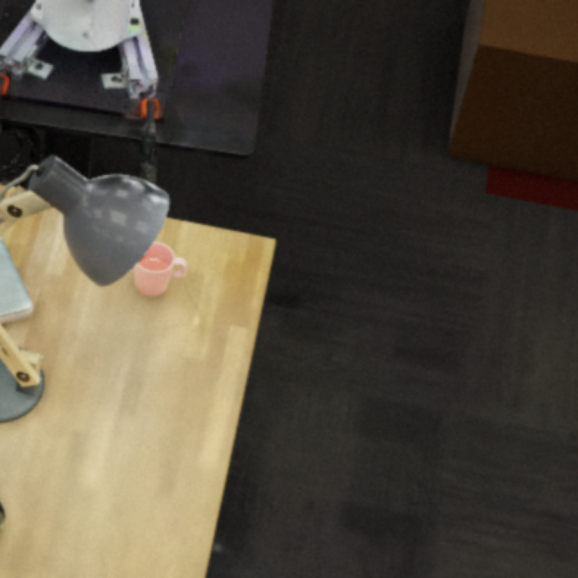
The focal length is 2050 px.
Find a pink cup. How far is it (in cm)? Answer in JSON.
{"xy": [150, 266], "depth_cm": 314.7}
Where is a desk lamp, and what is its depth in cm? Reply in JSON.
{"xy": [105, 224], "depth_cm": 260.8}
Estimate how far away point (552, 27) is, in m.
4.185
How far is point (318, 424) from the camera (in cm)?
392.8
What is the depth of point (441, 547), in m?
3.770
